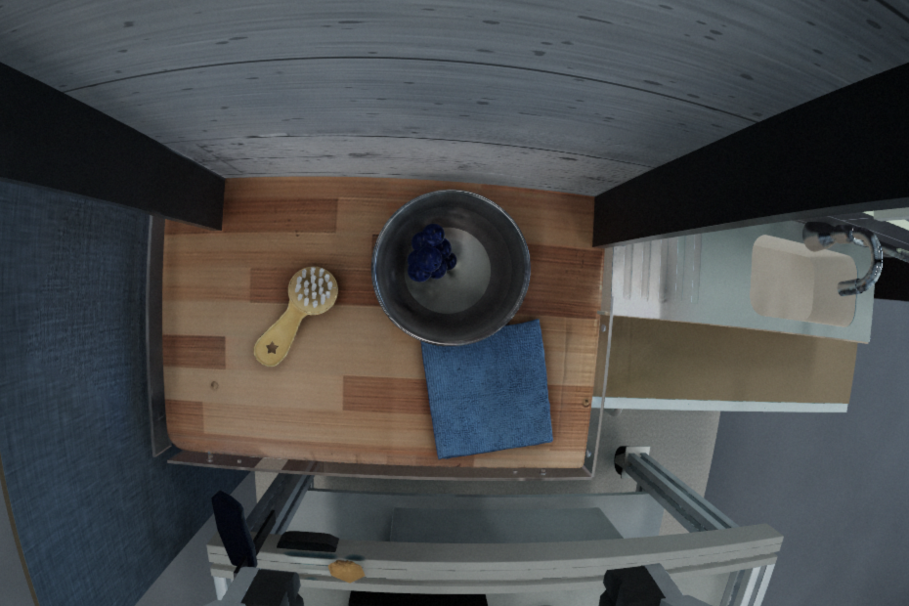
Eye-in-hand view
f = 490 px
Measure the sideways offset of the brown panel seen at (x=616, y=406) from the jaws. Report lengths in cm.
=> right 18.9 centimetres
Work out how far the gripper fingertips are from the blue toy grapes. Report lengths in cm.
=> roughly 29.0 centimetres
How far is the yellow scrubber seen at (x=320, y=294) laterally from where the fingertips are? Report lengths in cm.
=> left 9.8 centimetres
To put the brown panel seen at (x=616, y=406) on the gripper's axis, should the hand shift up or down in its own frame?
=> down
